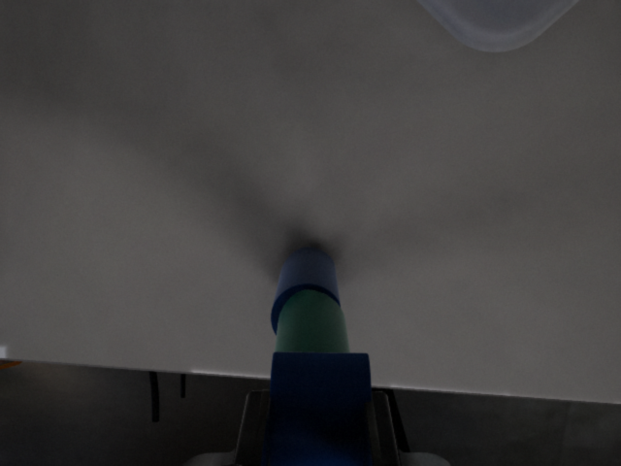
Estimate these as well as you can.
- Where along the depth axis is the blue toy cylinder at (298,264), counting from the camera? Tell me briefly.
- Close to 290mm.
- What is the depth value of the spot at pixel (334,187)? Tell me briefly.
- 312mm from the camera.
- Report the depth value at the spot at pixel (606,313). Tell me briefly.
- 328mm or so.
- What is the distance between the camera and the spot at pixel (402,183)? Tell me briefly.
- About 312mm from the camera.
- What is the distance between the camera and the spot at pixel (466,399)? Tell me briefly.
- Approximately 1285mm.
